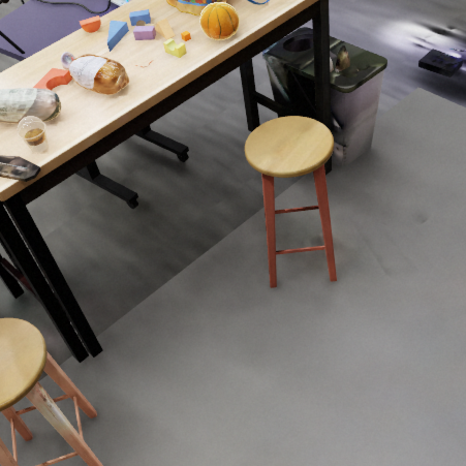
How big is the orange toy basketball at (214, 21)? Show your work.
Physical size: about 14.2 cm
Endpoints: (199, 21), (239, 21)
Size in the image = 239 - 199 = 40 px
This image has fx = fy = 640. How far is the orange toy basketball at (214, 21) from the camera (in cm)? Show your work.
Depth = focal length * physical size / size in the image = 640 * 14.2 / 40 = 227.2 cm
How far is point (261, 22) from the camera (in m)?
2.36
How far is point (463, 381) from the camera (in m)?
2.40
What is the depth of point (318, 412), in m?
2.40
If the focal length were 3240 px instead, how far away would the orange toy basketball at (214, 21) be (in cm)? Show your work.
Depth = focal length * physical size / size in the image = 3240 * 14.2 / 40 = 1150.2 cm
